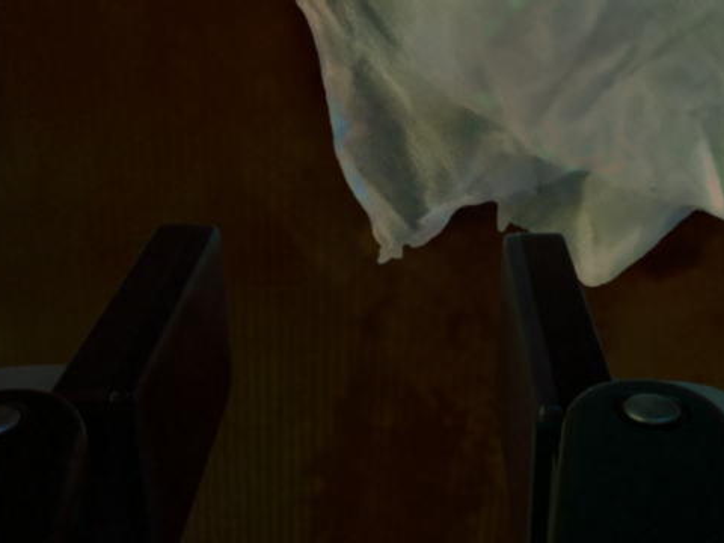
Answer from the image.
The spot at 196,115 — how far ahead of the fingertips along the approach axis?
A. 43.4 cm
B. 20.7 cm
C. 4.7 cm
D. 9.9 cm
D

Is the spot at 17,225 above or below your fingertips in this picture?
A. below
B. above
B

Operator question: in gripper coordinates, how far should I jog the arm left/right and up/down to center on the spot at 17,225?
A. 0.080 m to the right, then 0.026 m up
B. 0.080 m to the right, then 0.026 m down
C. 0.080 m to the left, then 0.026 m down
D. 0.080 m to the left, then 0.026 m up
C

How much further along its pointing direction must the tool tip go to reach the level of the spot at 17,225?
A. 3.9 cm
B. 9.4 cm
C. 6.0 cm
B

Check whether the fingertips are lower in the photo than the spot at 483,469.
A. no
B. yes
A

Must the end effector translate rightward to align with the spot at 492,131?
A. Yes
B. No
A

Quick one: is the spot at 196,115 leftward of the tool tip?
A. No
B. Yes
B

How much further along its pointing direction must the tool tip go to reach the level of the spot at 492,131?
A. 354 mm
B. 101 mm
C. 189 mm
B

